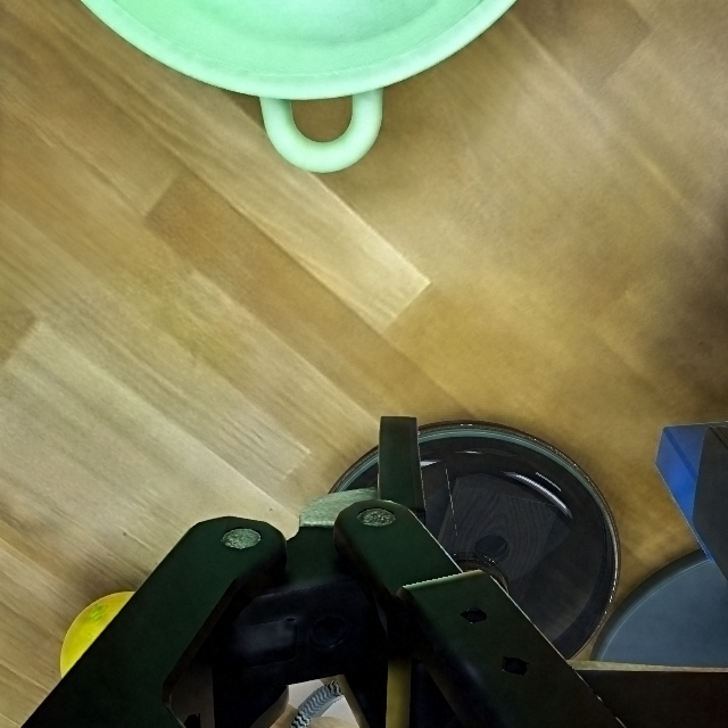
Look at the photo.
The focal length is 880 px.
How far does the camera sit from the surface at (601, 15)?
Approx. 27.8 cm.

nearer the camera? the surface at (197, 33) or the surface at (652, 627)
The surface at (197, 33).

How far back from the lens is the surface at (431, 411)?
Approx. 33.4 cm.

How far is the surface at (360, 129) from the surface at (431, 411)?
Approx. 12.3 cm.

Who's closer to the camera, the surface at (360, 129) or the surface at (614, 486)?
The surface at (360, 129).

The surface at (104, 615): more than 20 cm from the lens or not?
Yes.

dist the surface at (614, 486) to the surface at (652, 627)?
Approx. 6.5 cm.

